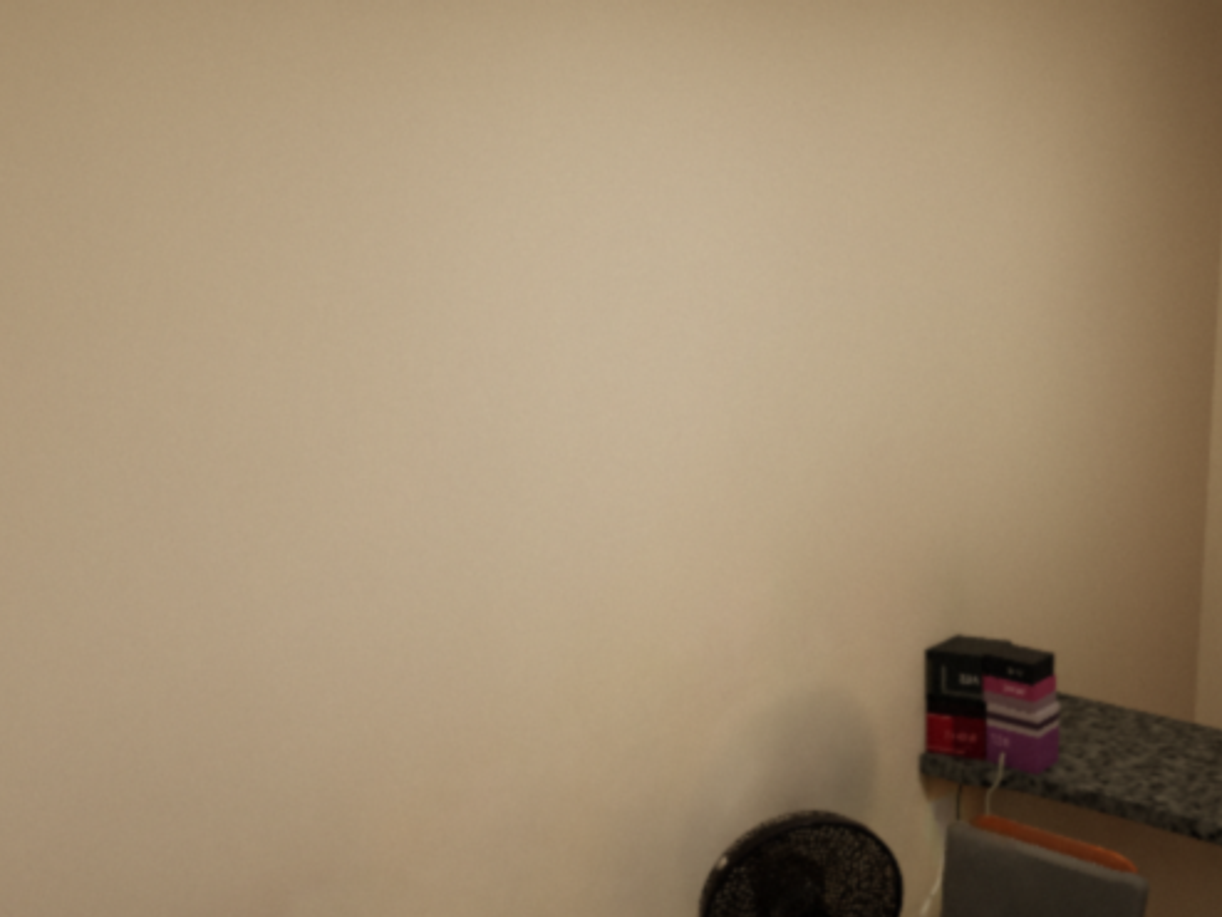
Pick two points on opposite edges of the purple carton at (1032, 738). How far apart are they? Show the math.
Real size ~ 15.2 cm
Opposite edges: (986, 738), (1058, 738)
Apparent size = 1058 - 986 = 72 px
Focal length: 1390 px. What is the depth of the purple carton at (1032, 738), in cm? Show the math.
Depth = focal length * real size / apparent size = 1390 * 15.2 / 72 = 293.4 cm
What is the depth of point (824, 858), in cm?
221.8
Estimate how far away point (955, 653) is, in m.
2.962
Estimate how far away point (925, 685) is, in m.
3.011
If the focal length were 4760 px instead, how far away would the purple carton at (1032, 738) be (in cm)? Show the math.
Depth = focal length * real size / apparent size = 4760 * 15.2 / 72 = 1004.9 cm
